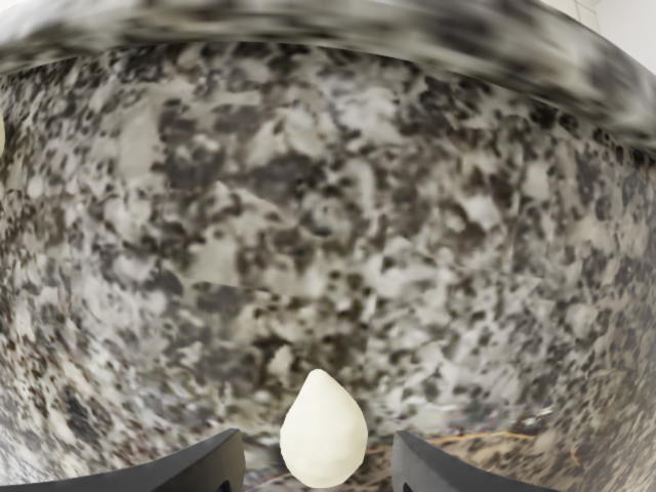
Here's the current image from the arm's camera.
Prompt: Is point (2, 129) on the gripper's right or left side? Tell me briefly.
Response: Left for point (2, 129).

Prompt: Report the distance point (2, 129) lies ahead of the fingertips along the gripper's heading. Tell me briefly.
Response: Around 0.8 cm to go.

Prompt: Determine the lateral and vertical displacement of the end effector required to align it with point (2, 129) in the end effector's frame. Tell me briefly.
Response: The gripper should go 12.9 cm left and 10.0 cm up.

